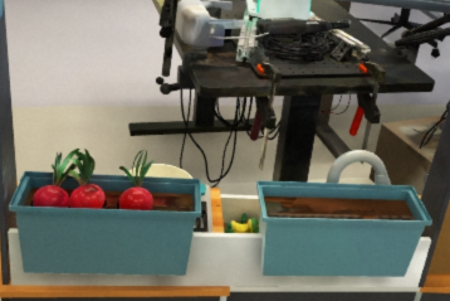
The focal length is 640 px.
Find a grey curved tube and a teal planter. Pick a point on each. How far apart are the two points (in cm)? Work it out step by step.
Grey curved tube: at (371, 158), depth ≈ 103.0 cm
Teal planter: at (290, 241), depth ≈ 95.2 cm
Difference across the image ≈ 17.7 cm
Depth difference = 103.0 - 95.2 = 7.8 cm
Straight-line distance = √(difference across the image² + depth difference²) = √(17.7² + 7.8²) = 19.3 cm
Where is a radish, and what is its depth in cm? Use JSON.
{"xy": [140, 200], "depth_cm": 92.0}
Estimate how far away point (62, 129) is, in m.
2.55
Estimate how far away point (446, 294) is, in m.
1.10
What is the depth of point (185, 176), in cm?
113.4
